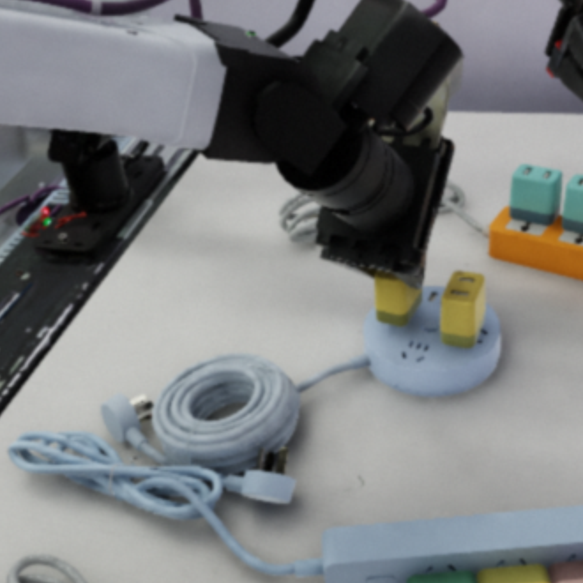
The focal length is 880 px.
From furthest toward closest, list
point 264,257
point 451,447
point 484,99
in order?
point 484,99, point 264,257, point 451,447

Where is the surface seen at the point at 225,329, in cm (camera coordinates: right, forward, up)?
(-5.9, 78.1, -3.4)

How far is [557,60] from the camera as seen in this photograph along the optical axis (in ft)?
1.942

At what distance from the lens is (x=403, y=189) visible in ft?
1.909

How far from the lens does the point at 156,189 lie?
3.305ft

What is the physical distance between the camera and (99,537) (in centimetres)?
60.5

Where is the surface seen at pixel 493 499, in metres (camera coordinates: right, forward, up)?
(0.138, 0.596, -0.142)

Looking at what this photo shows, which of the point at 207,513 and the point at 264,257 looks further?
the point at 264,257

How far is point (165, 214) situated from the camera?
95.7 cm

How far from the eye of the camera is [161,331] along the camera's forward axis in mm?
789

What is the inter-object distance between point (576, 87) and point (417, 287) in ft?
0.605

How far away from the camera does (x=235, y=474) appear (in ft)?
2.099

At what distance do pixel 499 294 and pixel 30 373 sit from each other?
42.0 centimetres

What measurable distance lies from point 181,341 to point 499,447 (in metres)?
0.293

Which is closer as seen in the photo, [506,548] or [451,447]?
[506,548]

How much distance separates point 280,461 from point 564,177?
0.497 m

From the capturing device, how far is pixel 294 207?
34.32 inches
